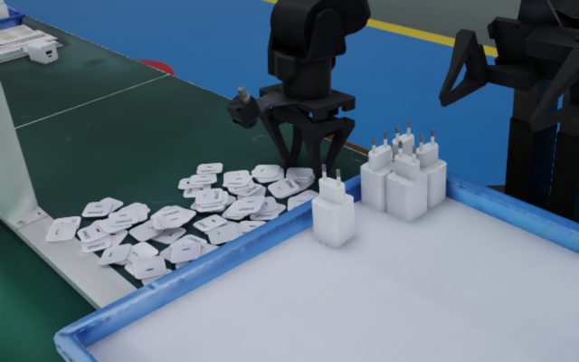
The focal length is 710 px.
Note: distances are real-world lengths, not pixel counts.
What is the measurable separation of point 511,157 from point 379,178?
0.674 meters

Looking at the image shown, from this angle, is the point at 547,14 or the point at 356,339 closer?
the point at 356,339

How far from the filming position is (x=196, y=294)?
25.77 inches

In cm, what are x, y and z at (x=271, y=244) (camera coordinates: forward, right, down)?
(71.1, -1.8, 6.4)

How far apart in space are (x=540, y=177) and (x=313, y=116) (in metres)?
0.733

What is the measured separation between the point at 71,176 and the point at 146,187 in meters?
0.114

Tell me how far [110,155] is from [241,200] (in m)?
0.247

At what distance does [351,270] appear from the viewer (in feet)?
2.194

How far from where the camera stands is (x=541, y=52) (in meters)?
0.672

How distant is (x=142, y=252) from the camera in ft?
2.406

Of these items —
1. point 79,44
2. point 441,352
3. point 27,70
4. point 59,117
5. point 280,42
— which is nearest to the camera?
point 441,352

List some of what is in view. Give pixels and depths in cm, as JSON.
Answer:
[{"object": "white charger", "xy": [433, 166], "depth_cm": 74.1}, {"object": "loose white face plate", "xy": [298, 173], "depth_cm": 85.1}, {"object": "blue tray", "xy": [148, 300], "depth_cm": 63.1}]

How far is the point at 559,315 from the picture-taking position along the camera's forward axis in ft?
1.942

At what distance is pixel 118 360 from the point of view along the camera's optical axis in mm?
585

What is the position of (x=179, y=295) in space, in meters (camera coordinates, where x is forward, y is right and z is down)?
(0.652, -0.101, 0.105)

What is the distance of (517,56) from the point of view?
0.729 meters

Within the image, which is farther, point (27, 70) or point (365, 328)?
point (27, 70)

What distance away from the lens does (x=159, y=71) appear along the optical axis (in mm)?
1220
